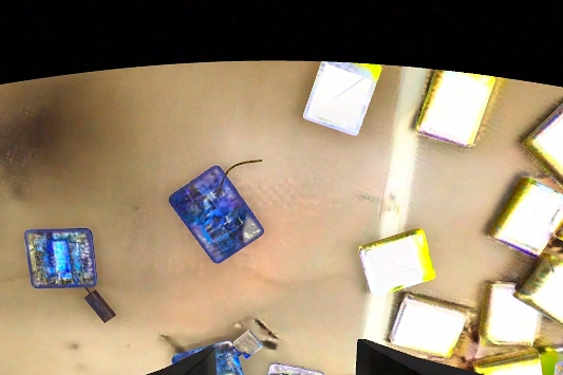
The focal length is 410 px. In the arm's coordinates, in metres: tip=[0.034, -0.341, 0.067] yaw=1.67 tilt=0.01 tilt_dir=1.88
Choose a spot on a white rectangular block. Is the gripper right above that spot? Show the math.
White rectangular block: at (519, 228)
Spot straight below the gripper: (280, 275)
Error right in the image ≈ 0.113 m
Error up in the image ≈ 0.025 m
Image right, in the arm's axes = (cos(yaw), sin(yaw)) = (cos(1.67), sin(1.67)) = (-0.099, 0.995)
Image up, in the arm's axes = (-sin(yaw), cos(yaw)) = (-0.995, -0.099)
Move = error right · image right + error up · image up = 0.113 · (-0.099, 0.995) + 0.025 · (-0.995, -0.099) = (-0.036, 0.110) m
Target = tip + move = (0.034, -0.341) + (-0.036, 0.110) = (-0.002, -0.231) m
Length of the move = √((-0.036)² + 0.110²) = 0.116 m
Lined up (within 0.02 m)? 0.116 ≥ 0.02, so no
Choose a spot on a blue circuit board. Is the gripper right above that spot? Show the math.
Blue circuit board: at (59, 251)
Spot straight below the gripper: (280, 275)
Error right in the image ≈ -0.107 m
Error up in the image ≈ 0.013 m
Image right, in the arm's axes = (cos(yaw), sin(yaw)) = (cos(1.67), sin(1.67)) = (-0.099, 0.995)
Image up, in the arm's axes = (-sin(yaw), cos(yaw)) = (-0.995, -0.099)
Move = error right · image right + error up · image up = -0.107 · (-0.099, 0.995) + 0.013 · (-0.995, -0.099) = (-0.002, -0.108) m
Target = tip + move = (0.034, -0.341) + (-0.002, -0.108) = (0.032, -0.449) m
Length of the move = √((-0.002)² + (-0.108)²) = 0.108 m
Lined up (within 0.02 m)? 0.108 ≥ 0.02, so no
